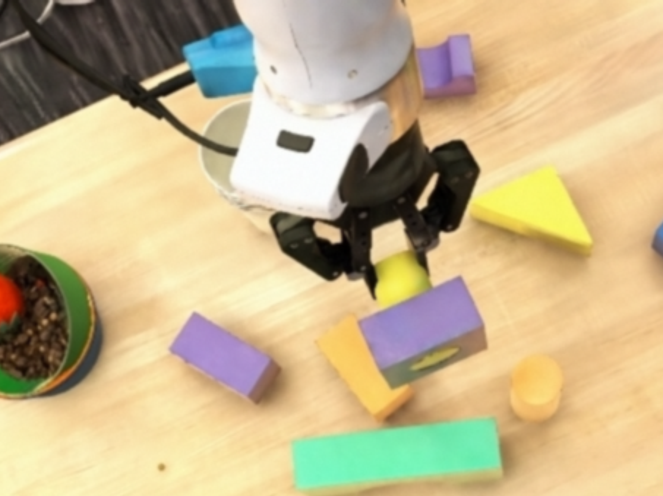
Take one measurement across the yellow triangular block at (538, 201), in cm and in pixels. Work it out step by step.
Physical size ~ 5.9 cm
Opposite edges: (527, 235), (552, 165)
Apparent size = sqrt((552 - 527)**2 + (235 - 165)**2) = 74 px
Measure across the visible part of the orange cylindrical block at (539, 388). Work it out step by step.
Physical size ~ 3.7 cm
Opposite edges: (511, 388), (561, 388)
Apparent size = 561 - 511 = 50 px
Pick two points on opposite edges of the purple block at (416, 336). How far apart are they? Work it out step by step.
Physical size ~ 7.5 cm
Opposite edges: (373, 356), (478, 310)
Apparent size = sqrt((478 - 373)**2 + (356 - 310)**2) = 115 px
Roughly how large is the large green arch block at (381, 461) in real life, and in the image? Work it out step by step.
Physical size ~ 15.2 cm
Opposite edges: (294, 471), (500, 448)
Apparent size = sqrt((500 - 294)**2 + (471 - 448)**2) = 207 px
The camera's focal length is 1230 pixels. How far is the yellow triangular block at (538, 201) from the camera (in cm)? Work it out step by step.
Distance = focal length * physical size / apparent size = 1230 * 5.9 / 74 = 98.1 cm
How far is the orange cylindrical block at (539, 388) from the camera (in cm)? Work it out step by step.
Distance = focal length * physical size / apparent size = 1230 * 3.7 / 50 = 91.0 cm
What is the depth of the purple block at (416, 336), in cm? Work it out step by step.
Distance = focal length * physical size / apparent size = 1230 * 7.5 / 115 = 80.2 cm
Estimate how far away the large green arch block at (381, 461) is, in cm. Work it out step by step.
Distance = focal length * physical size / apparent size = 1230 * 15.2 / 207 = 90.3 cm
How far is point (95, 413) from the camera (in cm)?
100.9
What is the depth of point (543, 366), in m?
0.904
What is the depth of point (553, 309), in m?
0.992
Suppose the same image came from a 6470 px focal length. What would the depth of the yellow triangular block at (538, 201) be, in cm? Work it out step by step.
Distance = focal length * physical size / apparent size = 6470 * 5.9 / 74 = 515.9 cm
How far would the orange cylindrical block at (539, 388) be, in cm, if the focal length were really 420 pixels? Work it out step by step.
Distance = focal length * physical size / apparent size = 420 * 3.7 / 50 = 31.1 cm
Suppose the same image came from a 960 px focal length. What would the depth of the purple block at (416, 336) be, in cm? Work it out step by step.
Distance = focal length * physical size / apparent size = 960 * 7.5 / 115 = 62.6 cm
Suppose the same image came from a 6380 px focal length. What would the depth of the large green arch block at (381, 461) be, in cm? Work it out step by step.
Distance = focal length * physical size / apparent size = 6380 * 15.2 / 207 = 468.5 cm
